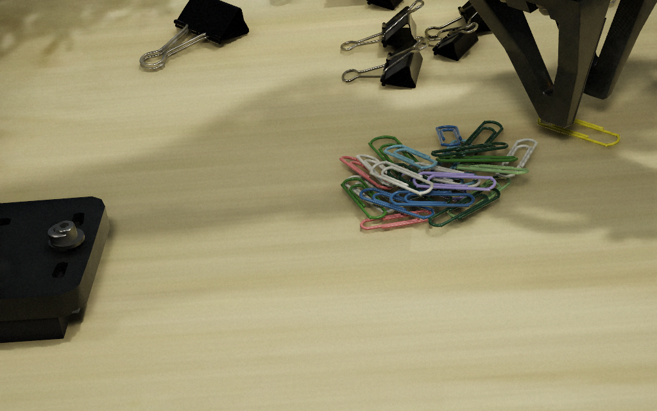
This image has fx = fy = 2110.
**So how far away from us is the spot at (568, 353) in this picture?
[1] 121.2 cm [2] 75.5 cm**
2

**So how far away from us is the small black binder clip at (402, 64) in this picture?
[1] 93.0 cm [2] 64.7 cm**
1

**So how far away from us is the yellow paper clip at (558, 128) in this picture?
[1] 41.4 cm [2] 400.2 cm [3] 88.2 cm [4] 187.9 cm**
3

